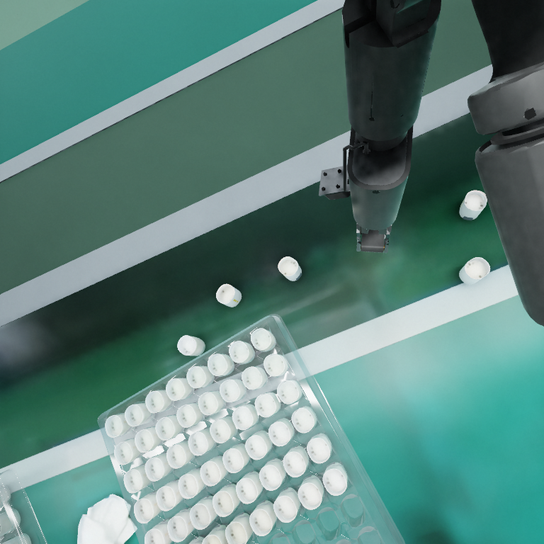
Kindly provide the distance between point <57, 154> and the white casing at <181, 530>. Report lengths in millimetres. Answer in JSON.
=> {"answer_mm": 698}
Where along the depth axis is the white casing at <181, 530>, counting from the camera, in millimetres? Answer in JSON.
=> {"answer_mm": 515}
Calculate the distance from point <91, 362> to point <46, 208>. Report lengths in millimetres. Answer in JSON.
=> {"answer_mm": 319}
